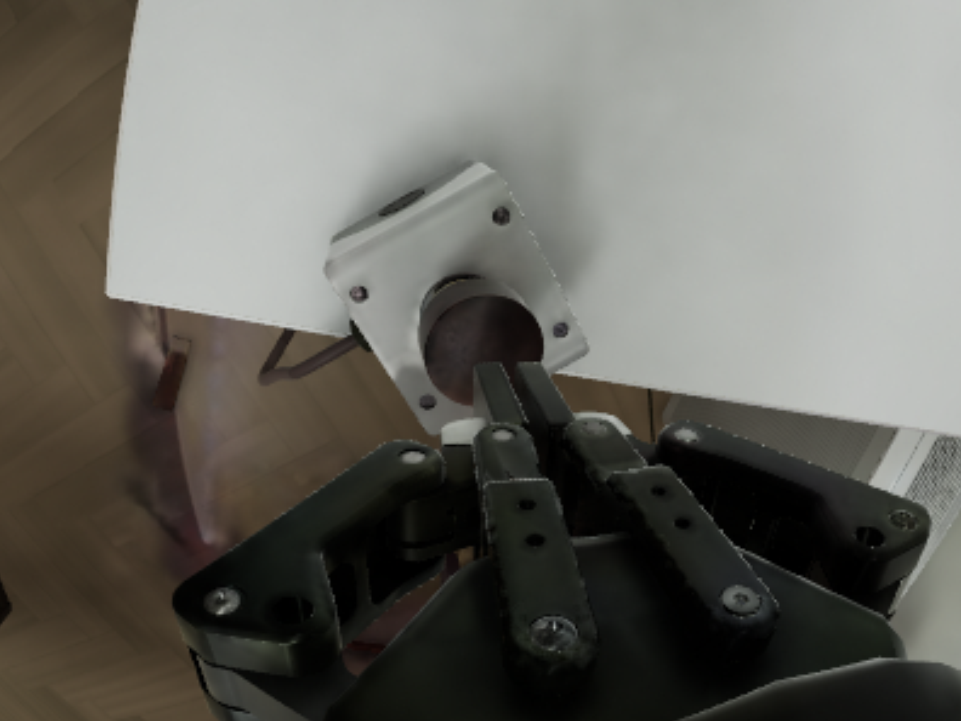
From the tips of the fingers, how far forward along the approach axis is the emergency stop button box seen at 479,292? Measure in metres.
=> 0.029 m
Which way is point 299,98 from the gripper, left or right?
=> left
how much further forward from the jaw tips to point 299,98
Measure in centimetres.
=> 12.5 cm
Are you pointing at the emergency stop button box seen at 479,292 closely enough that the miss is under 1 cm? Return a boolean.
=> false
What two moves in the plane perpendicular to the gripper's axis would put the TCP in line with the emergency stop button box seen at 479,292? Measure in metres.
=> left: 0.004 m, up: 0.021 m
